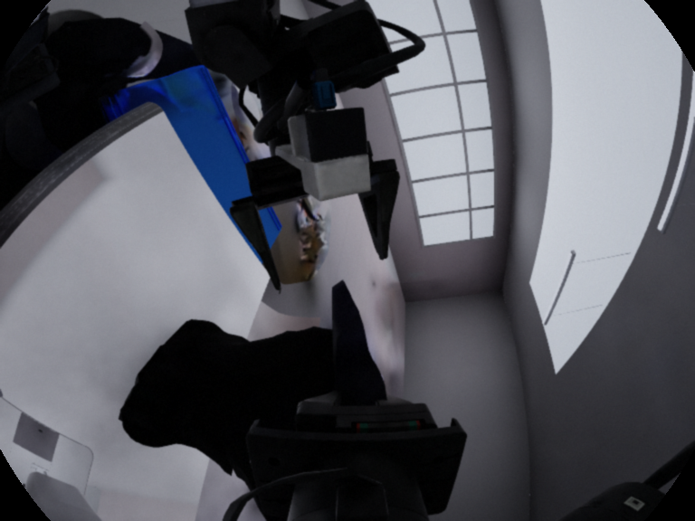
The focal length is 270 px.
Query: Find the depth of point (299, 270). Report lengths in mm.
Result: 1756
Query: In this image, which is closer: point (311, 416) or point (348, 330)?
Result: point (311, 416)
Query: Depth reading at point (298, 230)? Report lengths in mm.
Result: 1527
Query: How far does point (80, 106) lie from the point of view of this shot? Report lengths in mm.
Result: 299
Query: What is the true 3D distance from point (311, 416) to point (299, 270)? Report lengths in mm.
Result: 1665
